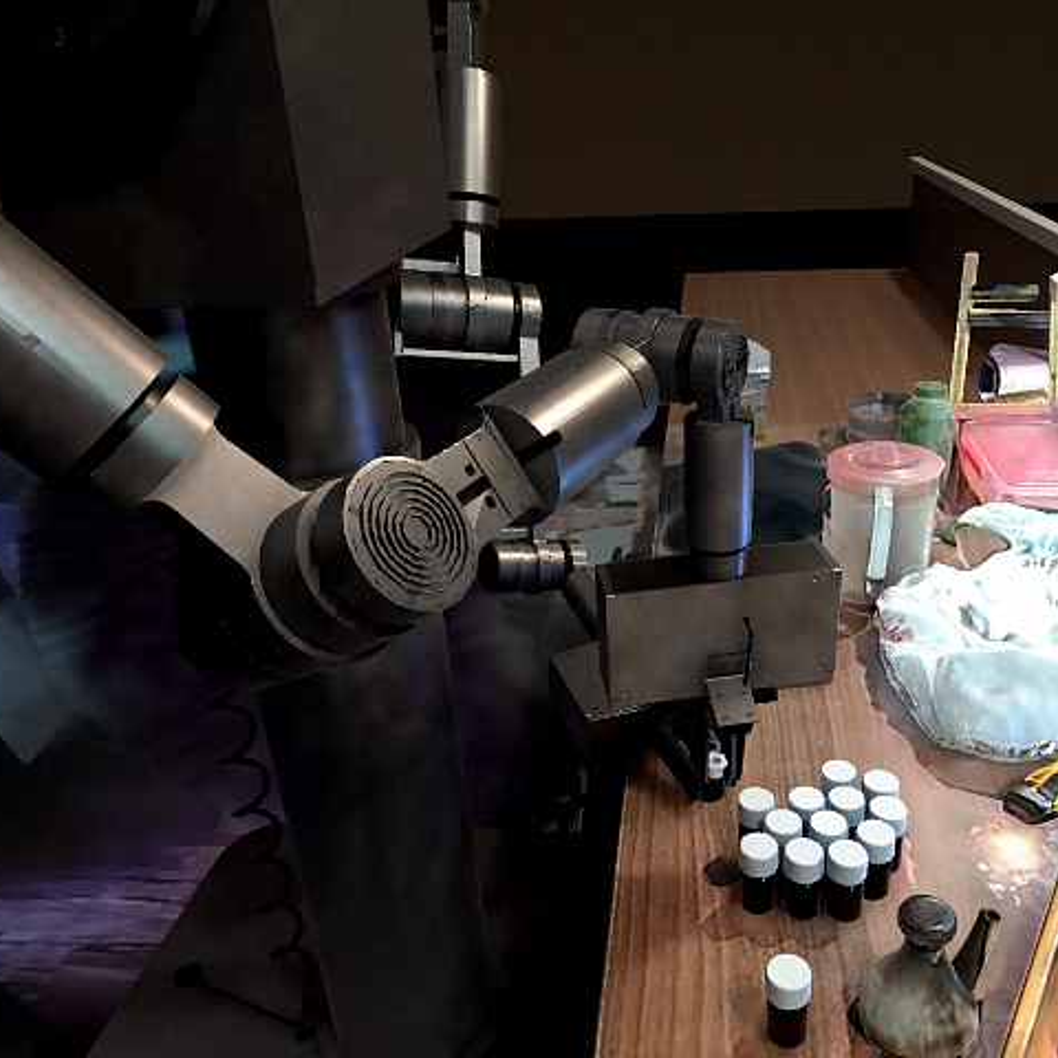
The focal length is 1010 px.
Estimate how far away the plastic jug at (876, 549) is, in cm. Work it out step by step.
Real span ~ 10.0 cm
Edge pixels: (831, 548), (930, 552)
Span in pixels = sqrt((930 - 831)**2 + (552 - 548)**2) = 99 px
Depth = focal length * real span / span in pixels = 1010 * 10.0 / 99 = 102.0 cm
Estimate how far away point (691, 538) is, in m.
0.620
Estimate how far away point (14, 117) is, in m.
0.538
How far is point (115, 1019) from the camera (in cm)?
101.9
